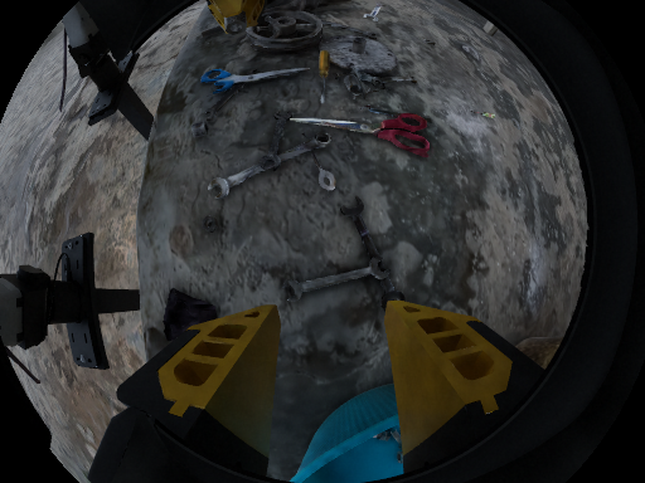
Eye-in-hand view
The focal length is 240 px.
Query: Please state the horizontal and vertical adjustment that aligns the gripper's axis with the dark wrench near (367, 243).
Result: Right by 49 mm, down by 65 mm.
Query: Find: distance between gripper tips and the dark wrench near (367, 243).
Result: ~194 mm.
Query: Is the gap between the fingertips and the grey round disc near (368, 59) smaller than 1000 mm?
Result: Yes.
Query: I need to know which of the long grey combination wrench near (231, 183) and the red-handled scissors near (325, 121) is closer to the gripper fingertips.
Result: The long grey combination wrench.
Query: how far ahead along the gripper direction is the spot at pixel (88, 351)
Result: ~21 mm.
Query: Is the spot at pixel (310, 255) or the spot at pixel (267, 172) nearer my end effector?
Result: The spot at pixel (310, 255).
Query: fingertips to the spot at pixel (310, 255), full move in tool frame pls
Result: Left by 19 mm, down by 78 mm, forward by 168 mm.
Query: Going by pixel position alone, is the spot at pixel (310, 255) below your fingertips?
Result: No.
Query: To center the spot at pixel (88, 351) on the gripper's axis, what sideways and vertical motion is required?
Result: Left by 345 mm, down by 163 mm.
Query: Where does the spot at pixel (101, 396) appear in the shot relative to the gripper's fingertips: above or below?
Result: Below.
